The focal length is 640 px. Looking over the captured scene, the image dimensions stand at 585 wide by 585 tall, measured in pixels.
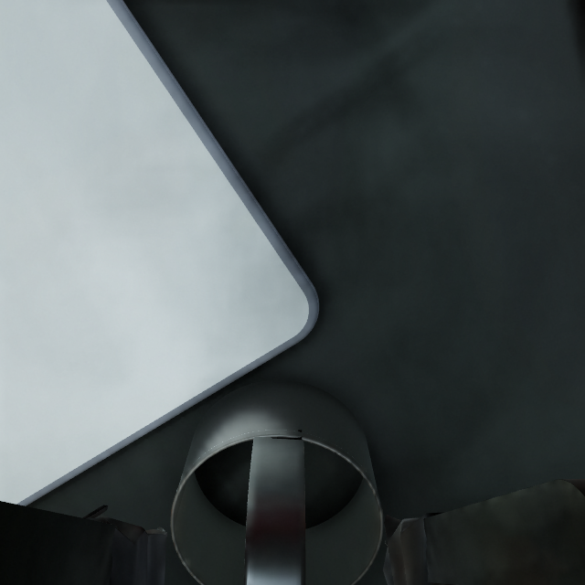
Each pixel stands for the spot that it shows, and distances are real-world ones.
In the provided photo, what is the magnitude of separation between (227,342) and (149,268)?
0.030 metres

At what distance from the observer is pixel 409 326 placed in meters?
0.188

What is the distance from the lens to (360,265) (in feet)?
0.599

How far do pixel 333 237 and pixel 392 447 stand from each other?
0.228 ft

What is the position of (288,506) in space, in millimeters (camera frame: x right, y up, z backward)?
(-1, -47, -139)

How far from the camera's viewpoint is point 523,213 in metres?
0.178

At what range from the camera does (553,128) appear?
0.172 metres

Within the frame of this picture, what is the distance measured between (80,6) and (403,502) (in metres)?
0.170

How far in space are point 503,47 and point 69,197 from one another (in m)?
0.121

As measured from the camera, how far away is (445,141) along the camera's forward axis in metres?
0.173

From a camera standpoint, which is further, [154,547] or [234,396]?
[234,396]

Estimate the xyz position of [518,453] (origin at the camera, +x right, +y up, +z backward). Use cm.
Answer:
(7.1, -5.1, -20.0)

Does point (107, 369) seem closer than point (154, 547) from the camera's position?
No

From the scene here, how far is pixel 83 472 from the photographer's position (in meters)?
0.202

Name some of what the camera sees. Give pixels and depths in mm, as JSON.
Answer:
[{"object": "metal cylinder", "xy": [251, 548], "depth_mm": 132}]

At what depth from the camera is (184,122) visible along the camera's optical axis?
0.164 metres

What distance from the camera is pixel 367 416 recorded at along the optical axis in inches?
7.72

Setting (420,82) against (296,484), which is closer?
(296,484)
